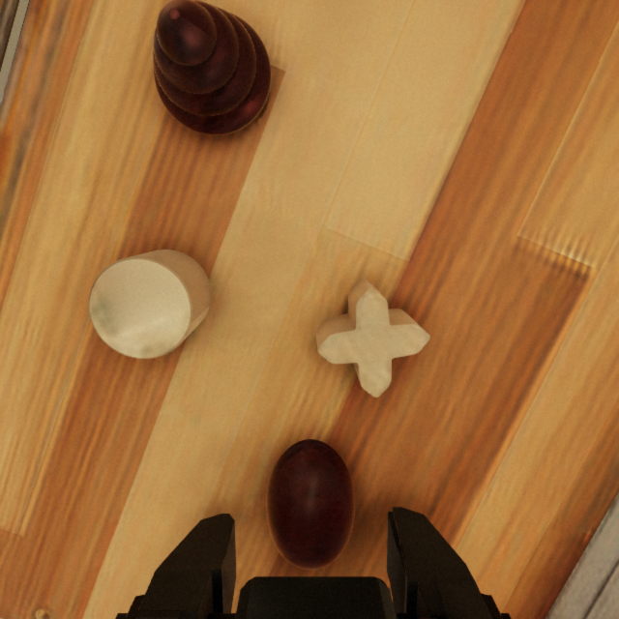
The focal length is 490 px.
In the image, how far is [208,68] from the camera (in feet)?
0.388

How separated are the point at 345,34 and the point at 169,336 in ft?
0.347

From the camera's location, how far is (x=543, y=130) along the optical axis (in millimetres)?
157

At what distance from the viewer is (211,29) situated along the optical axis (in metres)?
0.110

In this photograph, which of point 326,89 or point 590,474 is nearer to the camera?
point 326,89

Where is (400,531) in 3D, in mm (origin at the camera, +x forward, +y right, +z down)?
(147, 27, 67)

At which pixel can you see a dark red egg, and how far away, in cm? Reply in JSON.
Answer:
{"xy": [306, 508], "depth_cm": 16.5}

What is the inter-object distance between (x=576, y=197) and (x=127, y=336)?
0.484 ft

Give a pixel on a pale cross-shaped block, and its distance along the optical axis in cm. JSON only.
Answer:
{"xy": [391, 329], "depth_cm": 14.4}

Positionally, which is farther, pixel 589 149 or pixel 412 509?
pixel 412 509

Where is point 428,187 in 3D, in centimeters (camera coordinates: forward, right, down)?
(16.0, 3.9, -4.0)

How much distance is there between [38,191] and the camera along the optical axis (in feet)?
0.521

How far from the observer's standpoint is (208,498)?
18.0 centimetres

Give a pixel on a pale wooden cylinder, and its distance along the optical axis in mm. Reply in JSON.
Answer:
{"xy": [149, 299], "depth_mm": 136}

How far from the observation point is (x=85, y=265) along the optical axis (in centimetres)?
16.4

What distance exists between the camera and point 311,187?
160mm

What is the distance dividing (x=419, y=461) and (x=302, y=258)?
85 millimetres

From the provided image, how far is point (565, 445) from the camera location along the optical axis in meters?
0.178

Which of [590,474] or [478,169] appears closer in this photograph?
[478,169]

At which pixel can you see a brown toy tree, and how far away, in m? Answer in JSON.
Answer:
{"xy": [211, 55], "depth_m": 0.117}

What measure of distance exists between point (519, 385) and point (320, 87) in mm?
121
